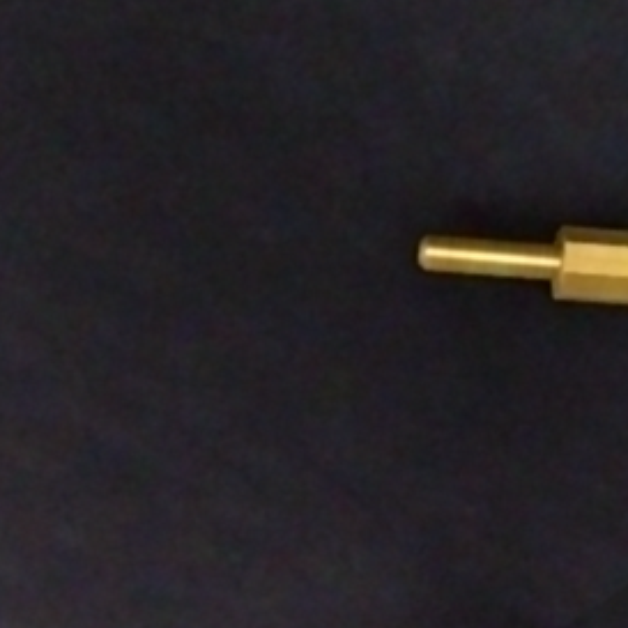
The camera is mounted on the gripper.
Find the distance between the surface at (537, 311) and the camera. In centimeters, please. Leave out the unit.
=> 15.5
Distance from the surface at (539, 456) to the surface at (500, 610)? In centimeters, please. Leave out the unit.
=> 4.6
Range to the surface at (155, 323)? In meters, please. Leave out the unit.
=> 0.165
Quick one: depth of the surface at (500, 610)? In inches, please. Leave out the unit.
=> 8.0
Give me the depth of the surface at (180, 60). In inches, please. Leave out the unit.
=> 5.4
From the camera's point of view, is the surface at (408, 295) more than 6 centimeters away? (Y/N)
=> Y
